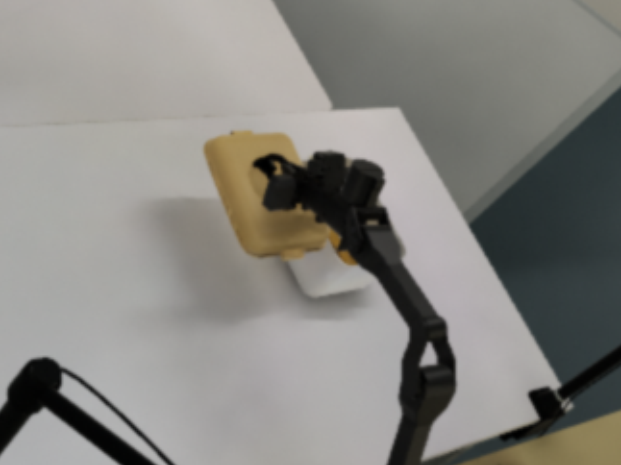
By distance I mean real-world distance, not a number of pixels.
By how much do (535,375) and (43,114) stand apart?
1.147 m

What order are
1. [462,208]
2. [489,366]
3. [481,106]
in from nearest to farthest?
[489,366] < [481,106] < [462,208]

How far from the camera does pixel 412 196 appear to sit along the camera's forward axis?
275.5cm

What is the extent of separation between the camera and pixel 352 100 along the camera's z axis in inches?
135.88

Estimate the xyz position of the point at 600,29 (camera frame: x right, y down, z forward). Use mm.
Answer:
(729, -509, 3109)

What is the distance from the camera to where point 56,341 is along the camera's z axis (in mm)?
2025

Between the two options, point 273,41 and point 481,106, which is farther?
point 481,106

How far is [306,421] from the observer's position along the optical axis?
7.276 ft

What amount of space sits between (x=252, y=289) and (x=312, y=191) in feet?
1.007

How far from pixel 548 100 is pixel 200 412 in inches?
61.78

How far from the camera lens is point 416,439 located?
1.950 m

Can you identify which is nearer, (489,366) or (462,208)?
(489,366)

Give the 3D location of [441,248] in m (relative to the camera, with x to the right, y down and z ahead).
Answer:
(0.283, 0.035, 2.706)

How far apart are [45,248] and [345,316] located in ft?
2.012

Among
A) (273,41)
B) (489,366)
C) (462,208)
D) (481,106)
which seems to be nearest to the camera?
(489,366)

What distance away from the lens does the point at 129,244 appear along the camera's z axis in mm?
2225

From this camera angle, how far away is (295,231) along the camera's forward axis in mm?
2184

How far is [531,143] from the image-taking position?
3.377m

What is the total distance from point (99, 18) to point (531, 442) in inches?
49.04

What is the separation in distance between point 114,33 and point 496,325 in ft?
3.299

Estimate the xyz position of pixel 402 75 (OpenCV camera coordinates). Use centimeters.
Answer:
(24.9, -42.3, 335.5)

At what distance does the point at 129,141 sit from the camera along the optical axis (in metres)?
2.371
